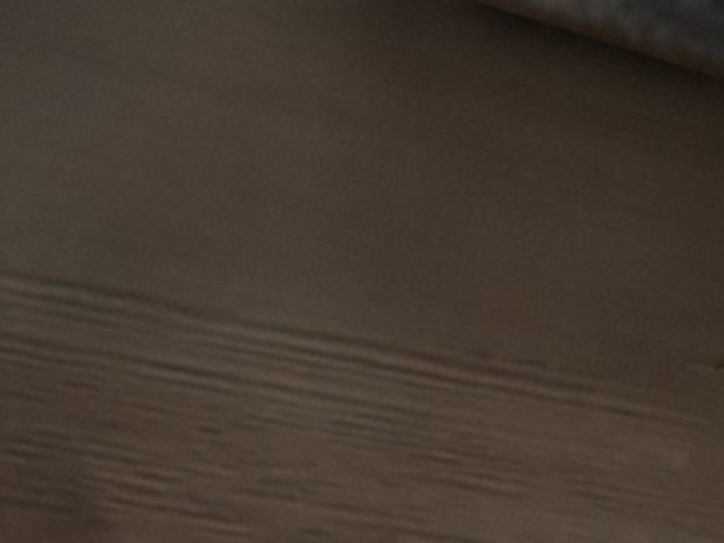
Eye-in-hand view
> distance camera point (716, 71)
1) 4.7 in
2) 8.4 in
1)
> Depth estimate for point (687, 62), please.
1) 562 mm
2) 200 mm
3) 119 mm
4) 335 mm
3)
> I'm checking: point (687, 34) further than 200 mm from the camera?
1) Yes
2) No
2)
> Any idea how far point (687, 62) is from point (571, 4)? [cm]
2.1 cm
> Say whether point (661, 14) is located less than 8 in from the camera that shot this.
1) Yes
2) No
1)
